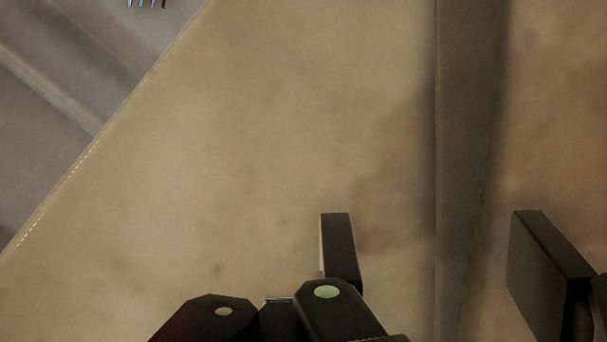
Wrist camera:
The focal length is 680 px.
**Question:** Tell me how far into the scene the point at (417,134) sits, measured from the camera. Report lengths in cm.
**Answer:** Looks like 17.2 centimetres.

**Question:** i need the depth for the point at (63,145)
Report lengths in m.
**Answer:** Maybe 0.341 metres.

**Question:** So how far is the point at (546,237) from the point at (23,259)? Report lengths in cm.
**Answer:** Roughly 13.4 centimetres.

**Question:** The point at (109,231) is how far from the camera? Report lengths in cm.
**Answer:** It's 18.1 centimetres away.

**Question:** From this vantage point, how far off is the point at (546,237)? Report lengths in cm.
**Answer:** Close to 15.0 centimetres.

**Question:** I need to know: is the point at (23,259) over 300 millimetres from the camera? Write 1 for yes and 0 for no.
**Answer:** 0

